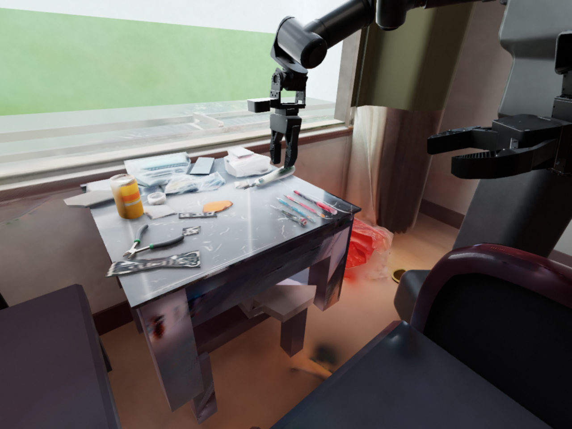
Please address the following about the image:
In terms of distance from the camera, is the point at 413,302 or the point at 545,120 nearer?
the point at 545,120

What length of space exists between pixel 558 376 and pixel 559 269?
0.632 feet

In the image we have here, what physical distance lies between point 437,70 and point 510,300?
1184mm

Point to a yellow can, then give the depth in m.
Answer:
(124,194), 0.624 m

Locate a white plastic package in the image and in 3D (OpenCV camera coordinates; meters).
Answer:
(238,166), at (-0.150, -0.153, 0.902)

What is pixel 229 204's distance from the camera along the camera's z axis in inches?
28.93

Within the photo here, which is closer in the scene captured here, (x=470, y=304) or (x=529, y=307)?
(x=529, y=307)

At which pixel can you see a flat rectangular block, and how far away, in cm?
(203, 166), 92.1 cm

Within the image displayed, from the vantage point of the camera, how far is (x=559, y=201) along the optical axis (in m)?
0.612

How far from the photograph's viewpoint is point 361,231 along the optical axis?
4.417 feet

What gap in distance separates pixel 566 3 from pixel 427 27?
831 millimetres

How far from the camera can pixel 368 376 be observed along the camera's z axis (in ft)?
1.880

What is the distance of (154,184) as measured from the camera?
816mm

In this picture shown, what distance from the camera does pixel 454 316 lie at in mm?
611

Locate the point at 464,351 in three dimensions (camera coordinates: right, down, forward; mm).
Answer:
(387, 297, 613)

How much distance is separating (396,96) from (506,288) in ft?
3.661

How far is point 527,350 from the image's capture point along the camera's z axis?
515 millimetres

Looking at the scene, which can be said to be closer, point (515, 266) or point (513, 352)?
point (515, 266)

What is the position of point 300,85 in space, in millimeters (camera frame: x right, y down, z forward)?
(39, -355, 777)

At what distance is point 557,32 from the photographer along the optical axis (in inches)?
20.32

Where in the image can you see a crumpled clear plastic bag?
(185, 186)
